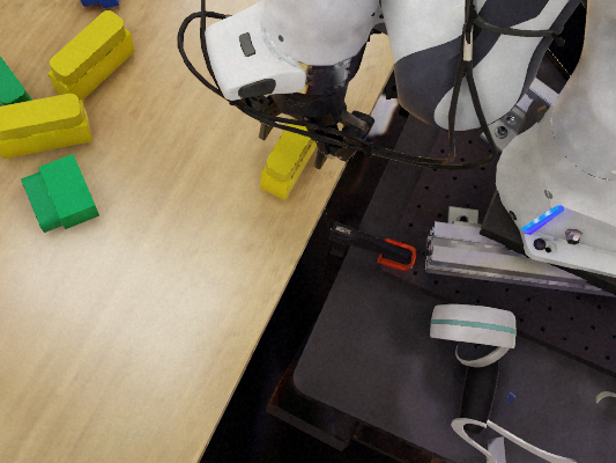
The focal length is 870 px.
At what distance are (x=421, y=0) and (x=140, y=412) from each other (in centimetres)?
48.4

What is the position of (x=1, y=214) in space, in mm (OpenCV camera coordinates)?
(-320, -17, 914)

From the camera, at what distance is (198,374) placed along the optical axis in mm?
873

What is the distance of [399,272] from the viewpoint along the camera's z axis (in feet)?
3.176

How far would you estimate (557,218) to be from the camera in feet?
2.858

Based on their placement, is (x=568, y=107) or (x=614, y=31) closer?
(x=614, y=31)

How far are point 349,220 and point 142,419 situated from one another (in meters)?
0.955

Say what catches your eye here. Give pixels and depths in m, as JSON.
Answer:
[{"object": "yellow block", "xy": [109, 49], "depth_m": 0.943}, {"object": "hand controller", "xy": [476, 326], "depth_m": 0.874}]

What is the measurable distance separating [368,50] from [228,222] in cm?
26.9

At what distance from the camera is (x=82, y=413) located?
0.852 meters

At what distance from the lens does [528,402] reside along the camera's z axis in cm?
94.4

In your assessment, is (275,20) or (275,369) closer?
(275,20)

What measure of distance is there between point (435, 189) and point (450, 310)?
0.567 ft

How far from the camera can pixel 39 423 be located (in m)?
0.846

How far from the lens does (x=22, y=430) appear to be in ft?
2.764

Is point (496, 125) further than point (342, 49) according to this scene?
Yes

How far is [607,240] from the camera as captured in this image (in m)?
0.890

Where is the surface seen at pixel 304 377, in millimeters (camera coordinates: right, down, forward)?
(-4, 157, 939)
